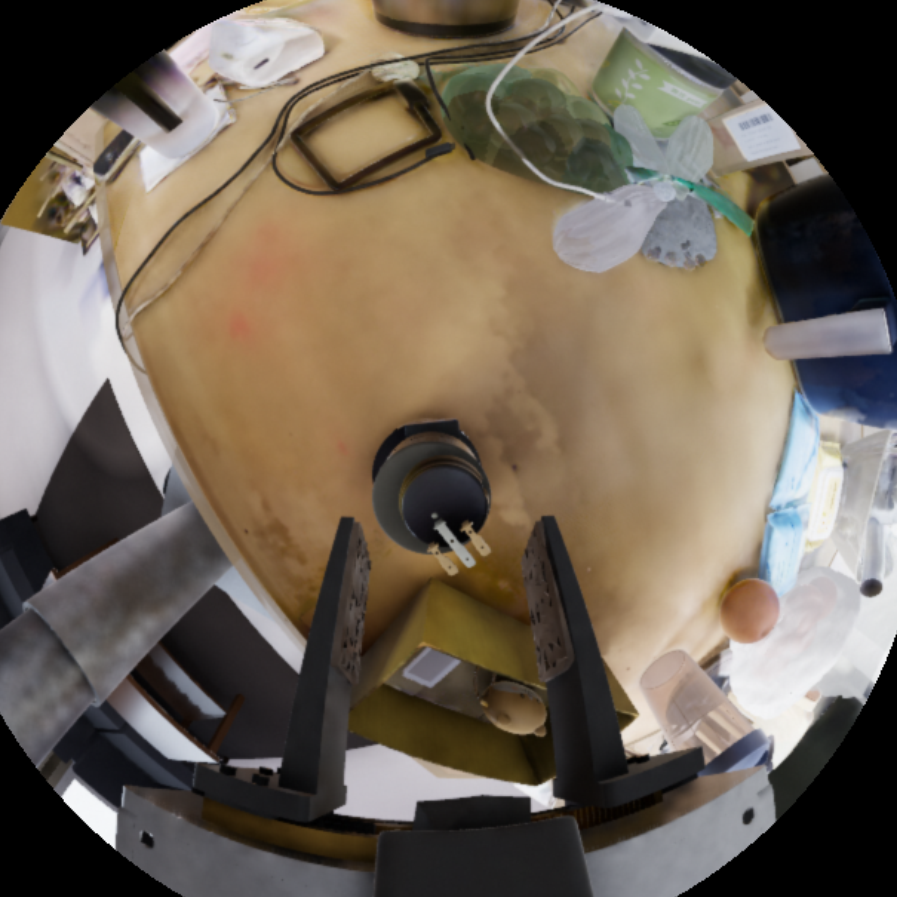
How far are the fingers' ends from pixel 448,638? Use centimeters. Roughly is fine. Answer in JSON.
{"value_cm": 11}
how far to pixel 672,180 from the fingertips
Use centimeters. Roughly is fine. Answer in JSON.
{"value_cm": 30}
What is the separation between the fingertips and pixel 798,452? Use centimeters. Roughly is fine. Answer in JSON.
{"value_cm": 39}
